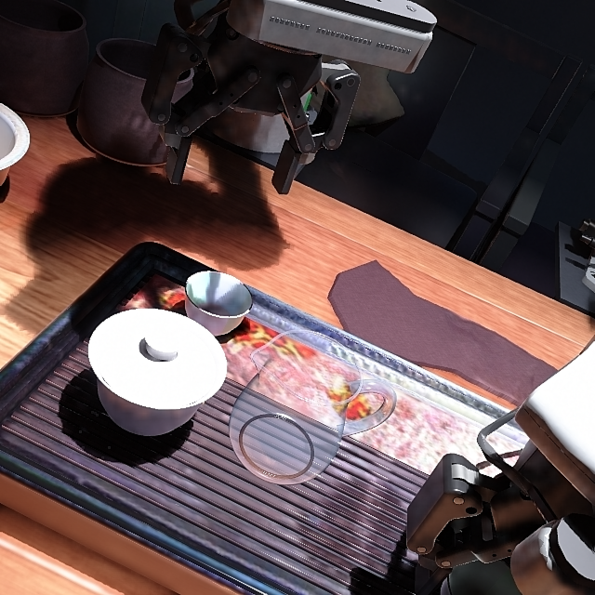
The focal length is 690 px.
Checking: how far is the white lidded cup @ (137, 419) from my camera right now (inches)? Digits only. 16.8
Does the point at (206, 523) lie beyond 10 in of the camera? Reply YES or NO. YES
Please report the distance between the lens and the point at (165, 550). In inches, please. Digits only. 15.6
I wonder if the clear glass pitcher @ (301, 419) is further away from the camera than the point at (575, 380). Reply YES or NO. YES
